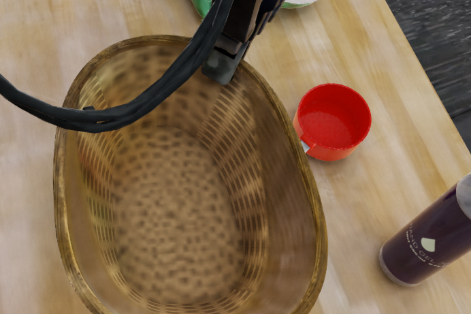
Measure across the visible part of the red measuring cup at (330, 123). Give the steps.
True size ~ 7.9 cm
Endpoints: (314, 157), (349, 87)
Size in pixels = sqrt((349 - 314)**2 + (157 - 87)**2) = 78 px
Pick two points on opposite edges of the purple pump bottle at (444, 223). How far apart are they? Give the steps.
True size ~ 4.7 cm
Endpoints: (430, 204), (467, 253)
Size in pixels = sqrt((467 - 430)**2 + (253 - 204)**2) = 61 px
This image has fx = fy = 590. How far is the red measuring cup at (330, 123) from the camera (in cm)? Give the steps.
Depth = focal length * true size / size in pixels = 590 * 7.9 / 78 = 59.8 cm
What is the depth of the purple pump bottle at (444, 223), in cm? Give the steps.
Depth = focal length * true size / size in pixels = 590 * 4.7 / 61 = 45.5 cm
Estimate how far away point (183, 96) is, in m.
0.44
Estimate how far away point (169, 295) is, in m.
0.39
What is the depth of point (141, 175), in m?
0.43
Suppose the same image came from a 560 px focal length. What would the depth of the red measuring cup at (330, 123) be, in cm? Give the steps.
Depth = focal length * true size / size in pixels = 560 * 7.9 / 78 = 56.7 cm
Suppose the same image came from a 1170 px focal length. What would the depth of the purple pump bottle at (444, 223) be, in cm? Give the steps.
Depth = focal length * true size / size in pixels = 1170 * 4.7 / 61 = 90.1 cm
